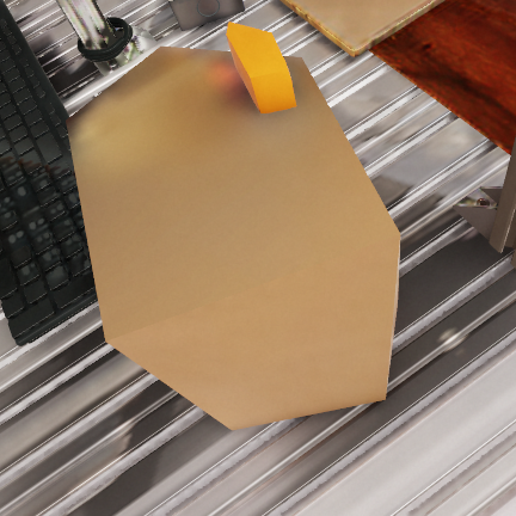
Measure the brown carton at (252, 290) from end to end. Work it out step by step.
Physical span ≈ 20.5 cm
Edge pixels: (204, 49), (279, 421)
Span in the image = √((279 - 204)² + (421 - 49)²) = 379 px
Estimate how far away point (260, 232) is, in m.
0.19
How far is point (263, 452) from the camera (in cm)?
31.7
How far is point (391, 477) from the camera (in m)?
0.30
